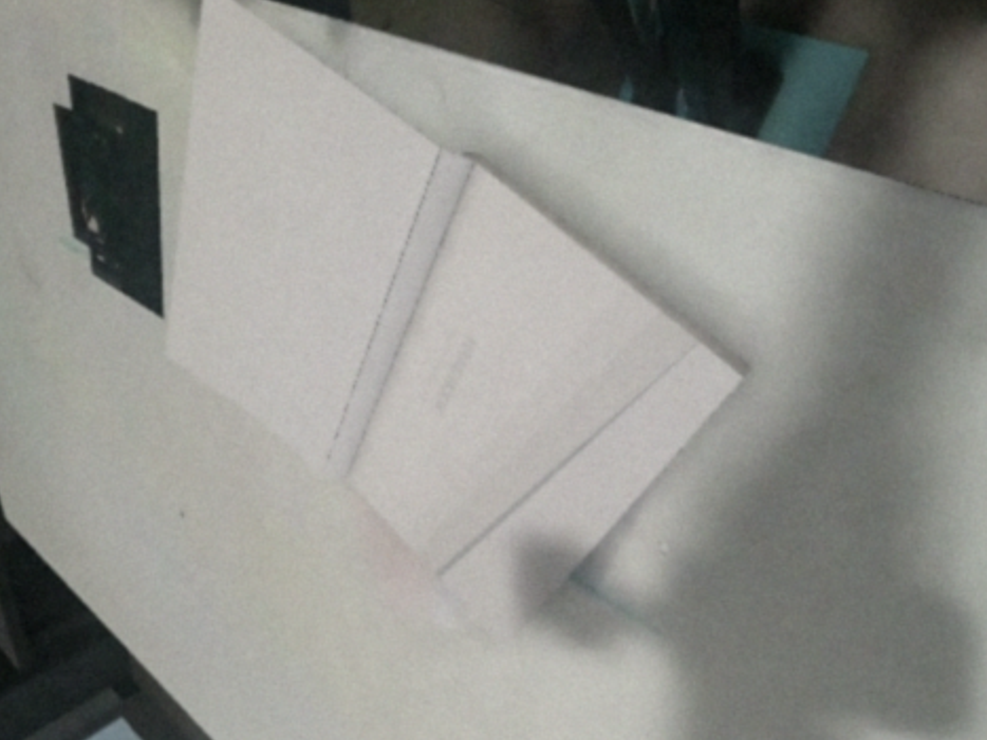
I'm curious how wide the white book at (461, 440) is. 28.4 centimeters.
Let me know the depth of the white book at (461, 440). 28.5 centimeters.
